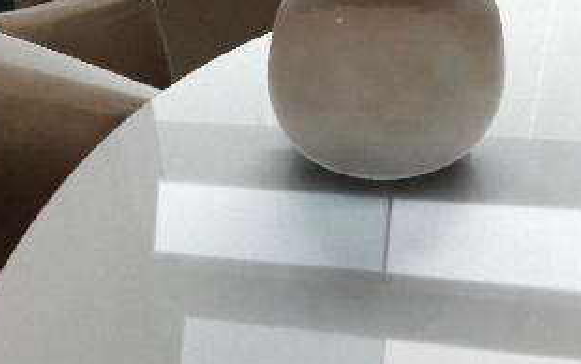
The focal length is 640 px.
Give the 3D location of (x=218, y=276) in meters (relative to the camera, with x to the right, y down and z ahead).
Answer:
(-0.016, 0.022, 0.144)

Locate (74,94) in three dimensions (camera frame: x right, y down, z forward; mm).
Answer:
(-87, -34, 263)

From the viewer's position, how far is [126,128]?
0.221 m

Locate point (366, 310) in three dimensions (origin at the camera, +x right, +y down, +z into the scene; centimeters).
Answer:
(1.6, 2.7, 13.1)

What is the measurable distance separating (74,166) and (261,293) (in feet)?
0.532

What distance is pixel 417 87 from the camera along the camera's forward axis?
0.503 feet

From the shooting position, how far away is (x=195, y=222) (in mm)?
165

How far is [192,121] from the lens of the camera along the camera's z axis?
0.224 m

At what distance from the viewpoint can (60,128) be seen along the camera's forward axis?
0.260 meters

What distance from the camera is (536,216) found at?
0.159 m

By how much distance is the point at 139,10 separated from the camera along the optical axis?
1.086 meters

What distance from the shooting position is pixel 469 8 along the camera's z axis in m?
0.156

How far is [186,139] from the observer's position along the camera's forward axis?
0.691 ft
